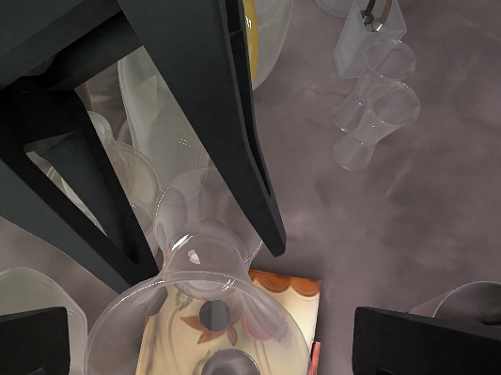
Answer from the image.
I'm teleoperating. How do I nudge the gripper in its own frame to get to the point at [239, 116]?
0.006 m to the right; 0.045 m up; 0.018 m forward.
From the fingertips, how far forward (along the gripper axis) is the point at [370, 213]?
0.399 m.
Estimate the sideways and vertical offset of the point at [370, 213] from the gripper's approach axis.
0.163 m to the right; 0.082 m down.
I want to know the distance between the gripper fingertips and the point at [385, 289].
0.421 m.
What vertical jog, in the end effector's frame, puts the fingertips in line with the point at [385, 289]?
0.146 m down.
